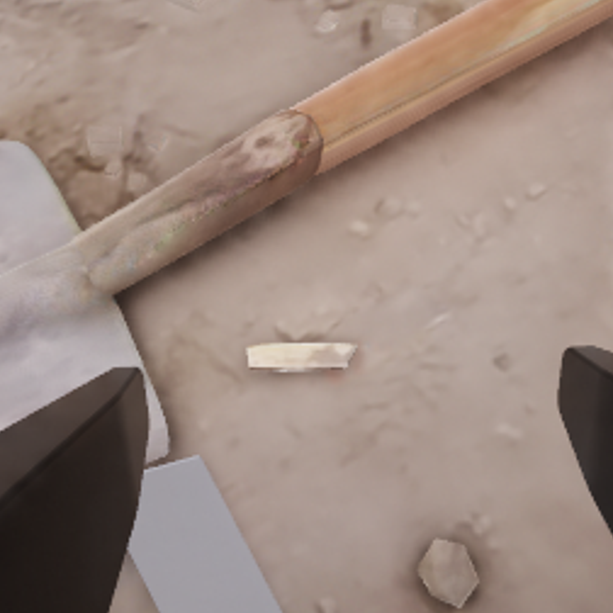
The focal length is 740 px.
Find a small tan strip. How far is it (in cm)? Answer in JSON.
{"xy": [259, 363], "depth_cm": 37.4}
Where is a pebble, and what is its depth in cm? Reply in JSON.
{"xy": [446, 572], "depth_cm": 32.3}
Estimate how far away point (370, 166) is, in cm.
41.2
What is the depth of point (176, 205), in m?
0.375
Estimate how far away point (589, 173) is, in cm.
39.5
